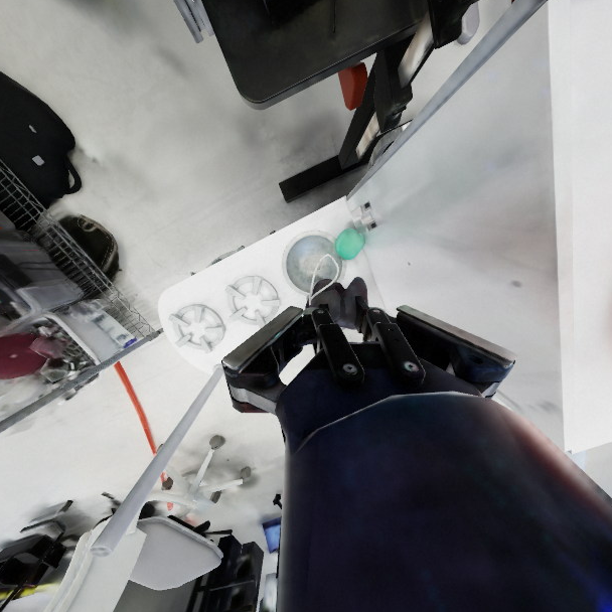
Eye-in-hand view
Q: What's the depth to the green toy at pixel column 344, row 249, in m?
A: Approximately 0.407m
Q: What's the depth to the black backpack at pixel column 37, row 125, in m?
A: Approximately 0.687m
Q: What's the depth to the dark toy at pixel column 321, row 291, in m?
A: Approximately 0.144m
Q: What's the depth to the office chair at pixel column 160, row 538, in m?
A: Approximately 0.850m
Q: What's the depth to the surface at column 505, row 294, in m?
A: Approximately 0.142m
Q: What's the depth to the light grey panel at pixel column 475, row 59, in m?
A: Approximately 0.101m
Q: Compute the depth of the surface at column 454, row 144 in camera coordinates. (Unit: m)
A: Approximately 0.131m
Q: how far away is the surface at column 217, row 407 from the camera in this shot
(Unit: m)
A: Approximately 1.179m
